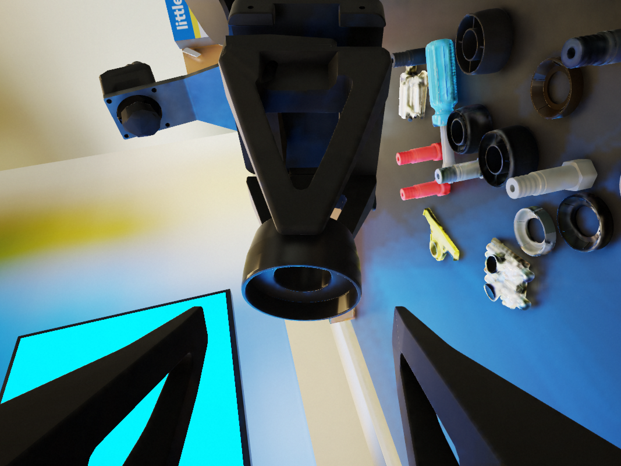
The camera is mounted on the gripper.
Input: Tell me: pixel (326, 159) or pixel (116, 121), which is nearer the camera? Use a full sentence.
Output: Between pixel (326, 159) and pixel (116, 121), the one more in the foreground is pixel (326, 159).
Input: What's the distance to the black ring at (570, 235) from the camera position? Use a full sentence.
Output: The distance between the lens and the black ring at (570, 235) is 27.9 centimetres.
Input: How far off is the blue screwdriver at (444, 56) from whoever took this picture? Use a full sentence.
Output: In camera coordinates, the blue screwdriver at (444, 56) has a depth of 37.7 centimetres.
Input: How far do you reckon pixel (431, 20) is from the blue screwdriver at (444, 56)? Use a full sentence.
Output: Taking depth into account, pixel (431, 20) and the blue screwdriver at (444, 56) are 6.7 centimetres apart.
Input: Does pixel (581, 99) lie beyond 40 centimetres of the camera?
Output: no
Input: Report the depth value at the black wheel at (268, 275). Use a full sentence.
Output: The camera depth at the black wheel at (268, 275) is 15.2 centimetres.
Input: Please report the distance between the lens and the light grey bolt at (450, 173). Use a full sentence.
Output: The distance from the camera to the light grey bolt at (450, 173) comes out to 35.0 centimetres.
